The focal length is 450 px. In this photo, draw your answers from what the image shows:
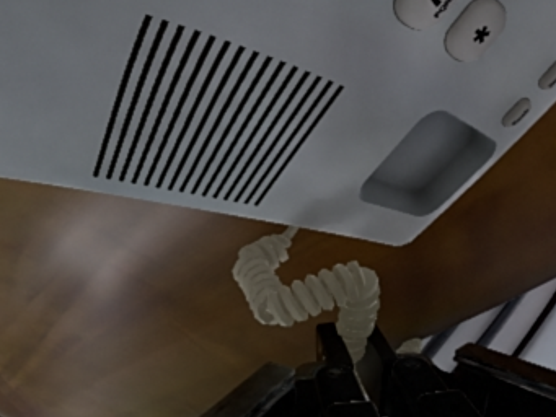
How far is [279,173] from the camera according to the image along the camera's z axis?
0.124m

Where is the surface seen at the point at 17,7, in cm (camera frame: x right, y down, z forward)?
(-4.7, -4.0, 6.8)

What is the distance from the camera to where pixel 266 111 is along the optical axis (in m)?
0.107

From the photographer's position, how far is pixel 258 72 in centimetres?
9.8

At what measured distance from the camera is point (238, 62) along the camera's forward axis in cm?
9.5

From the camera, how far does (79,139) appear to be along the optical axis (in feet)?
0.317

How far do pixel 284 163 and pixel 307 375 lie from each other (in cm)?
6.4

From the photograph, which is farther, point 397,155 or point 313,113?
point 397,155

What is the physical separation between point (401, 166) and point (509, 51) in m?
0.056

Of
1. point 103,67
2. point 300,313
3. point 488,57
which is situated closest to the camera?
point 103,67

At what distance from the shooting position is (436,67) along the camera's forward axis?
10.8 centimetres

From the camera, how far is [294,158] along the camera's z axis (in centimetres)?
12.2

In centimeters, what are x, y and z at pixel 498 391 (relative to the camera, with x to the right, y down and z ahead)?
(6.3, 4.8, 10.7)

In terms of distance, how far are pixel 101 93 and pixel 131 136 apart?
0.047ft

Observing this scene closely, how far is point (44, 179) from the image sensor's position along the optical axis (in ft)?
0.335

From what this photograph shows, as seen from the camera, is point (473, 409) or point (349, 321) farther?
point (349, 321)
